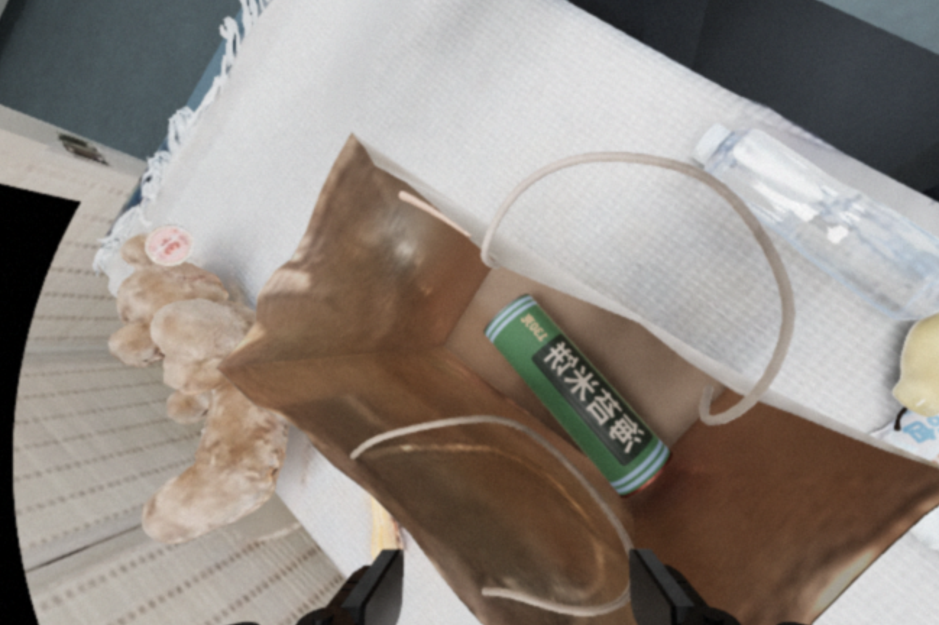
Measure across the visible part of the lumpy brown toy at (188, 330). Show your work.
Real span ≈ 33.7 cm
Edge pixels: (168, 224), (225, 525)
Span in pixels = √((225 − 168)² + (525 − 224)²) = 306 px
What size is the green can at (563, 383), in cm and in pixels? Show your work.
Real span ≈ 20.5 cm
Edge pixels: (499, 312), (652, 480)
Span in pixels = √((652 − 499)² + (480 − 312)²) = 227 px
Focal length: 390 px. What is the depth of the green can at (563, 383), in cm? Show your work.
Depth = focal length × real span / span in pixels = 390 × 20.5 / 227 = 35.2 cm
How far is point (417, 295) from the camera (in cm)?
34.8
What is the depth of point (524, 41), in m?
0.47
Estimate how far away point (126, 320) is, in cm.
46.0
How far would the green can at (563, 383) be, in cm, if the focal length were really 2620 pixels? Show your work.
Depth = focal length × real span / span in pixels = 2620 × 20.5 / 227 = 236.6 cm
